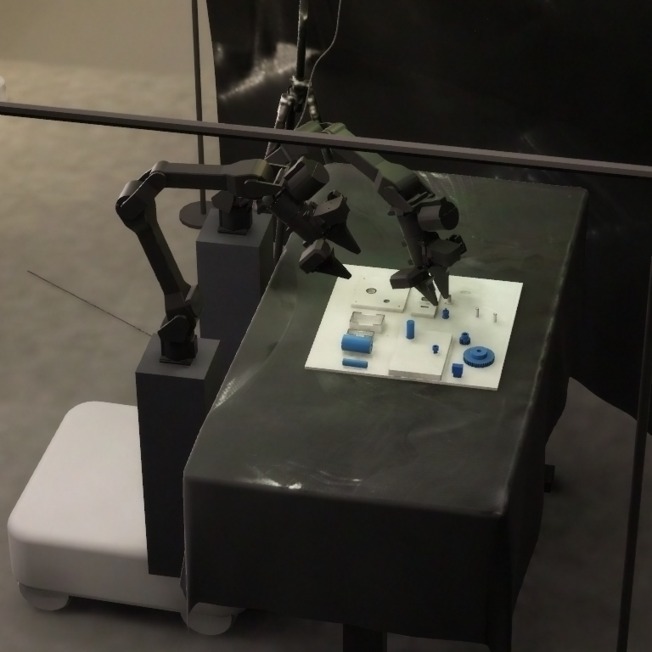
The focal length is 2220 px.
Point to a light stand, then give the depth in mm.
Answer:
(289, 110), 5037 mm

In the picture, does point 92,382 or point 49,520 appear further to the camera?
point 92,382

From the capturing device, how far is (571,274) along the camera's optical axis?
4.759 metres

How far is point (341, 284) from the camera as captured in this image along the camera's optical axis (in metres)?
4.636

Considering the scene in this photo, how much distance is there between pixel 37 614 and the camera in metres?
4.914

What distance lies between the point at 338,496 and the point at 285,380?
1.238 ft

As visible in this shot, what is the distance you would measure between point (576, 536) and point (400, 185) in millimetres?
1131

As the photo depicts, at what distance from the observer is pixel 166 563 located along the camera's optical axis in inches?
183.37

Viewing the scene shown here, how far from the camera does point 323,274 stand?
4681 mm

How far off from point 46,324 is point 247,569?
1833 mm

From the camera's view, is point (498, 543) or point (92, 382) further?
point (92, 382)

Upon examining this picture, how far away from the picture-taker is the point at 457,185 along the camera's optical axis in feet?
16.346

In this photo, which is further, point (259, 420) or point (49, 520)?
point (49, 520)

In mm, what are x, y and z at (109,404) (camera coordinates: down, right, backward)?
(183, -507, -5184)

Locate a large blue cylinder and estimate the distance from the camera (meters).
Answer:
(359, 345), 4.408 meters

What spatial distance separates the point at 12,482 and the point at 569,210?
4.892 ft

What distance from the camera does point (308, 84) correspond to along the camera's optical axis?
4997 mm

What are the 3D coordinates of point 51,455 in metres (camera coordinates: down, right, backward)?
(0.293, -0.622, -5.023)

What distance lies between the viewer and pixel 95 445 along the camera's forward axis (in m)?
5.053
